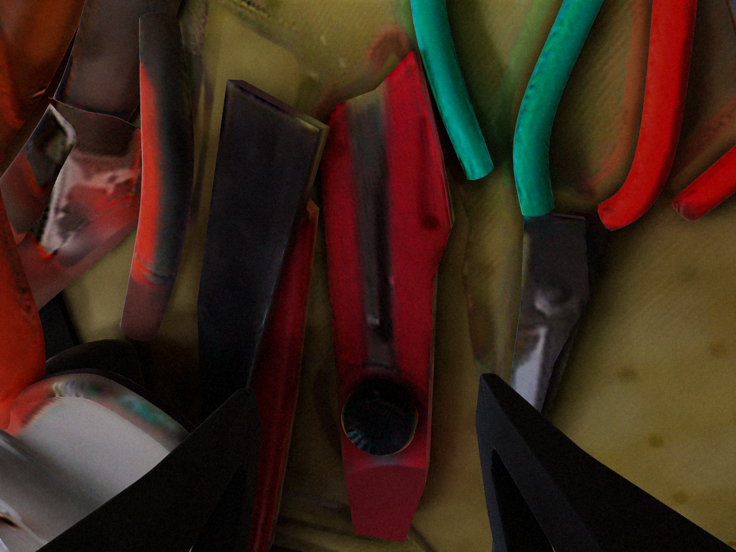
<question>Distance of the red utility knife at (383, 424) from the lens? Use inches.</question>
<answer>Around 6.5 inches.</answer>
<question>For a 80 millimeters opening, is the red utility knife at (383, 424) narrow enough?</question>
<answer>Yes</answer>
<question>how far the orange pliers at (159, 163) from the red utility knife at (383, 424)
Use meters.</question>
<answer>I get 0.100 meters.</answer>
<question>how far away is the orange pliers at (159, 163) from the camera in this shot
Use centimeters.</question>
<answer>Roughly 14.2 centimeters from the viewpoint.</answer>
